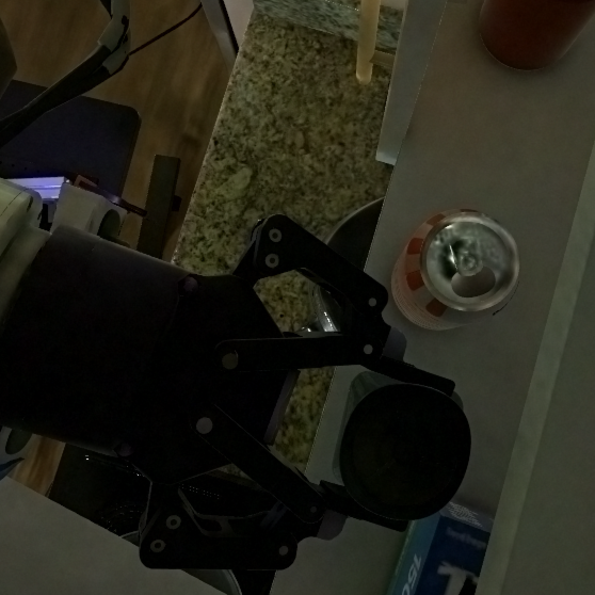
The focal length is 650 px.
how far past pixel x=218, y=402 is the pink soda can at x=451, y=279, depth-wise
roughly 10.1 centimetres
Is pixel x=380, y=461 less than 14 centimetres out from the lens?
nope
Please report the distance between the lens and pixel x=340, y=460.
roughly 25.9 centimetres
